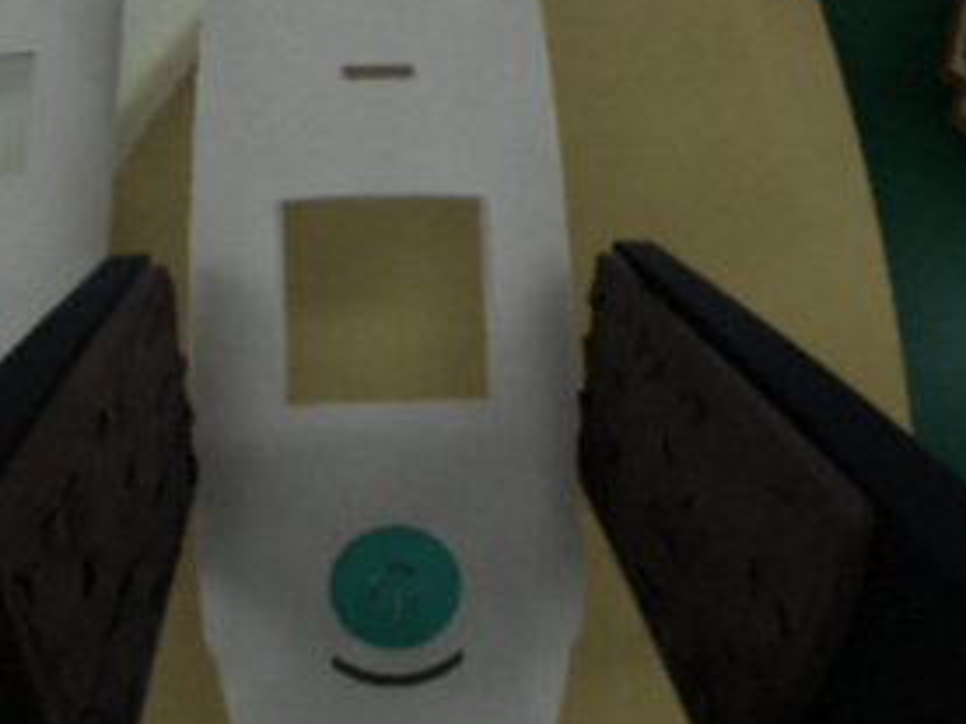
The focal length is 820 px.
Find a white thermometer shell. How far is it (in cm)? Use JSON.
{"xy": [425, 592], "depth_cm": 7.3}
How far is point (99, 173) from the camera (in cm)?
10.9
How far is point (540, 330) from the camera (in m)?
0.08
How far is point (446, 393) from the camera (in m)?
0.12
